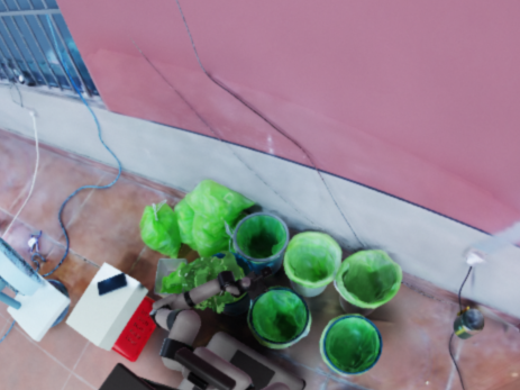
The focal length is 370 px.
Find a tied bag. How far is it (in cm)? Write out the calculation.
Pixel: (225, 210)
Edge pixels: (194, 188), (237, 215)
Size in pixels = sqrt((237 - 194)**2 + (215 - 188)**2) = 51 px
Physical size ~ 26.8 cm
Distance = focal length * physical size / size in pixels = 370 * 26.8 / 51 = 194.4 cm
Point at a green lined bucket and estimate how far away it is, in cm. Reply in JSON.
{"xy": [280, 310], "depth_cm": 179.2}
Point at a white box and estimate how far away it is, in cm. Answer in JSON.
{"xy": [84, 318], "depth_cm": 160.3}
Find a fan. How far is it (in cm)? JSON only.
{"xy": [46, 299], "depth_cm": 183.3}
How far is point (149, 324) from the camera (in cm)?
186.3
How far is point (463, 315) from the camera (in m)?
1.598
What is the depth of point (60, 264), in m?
2.150
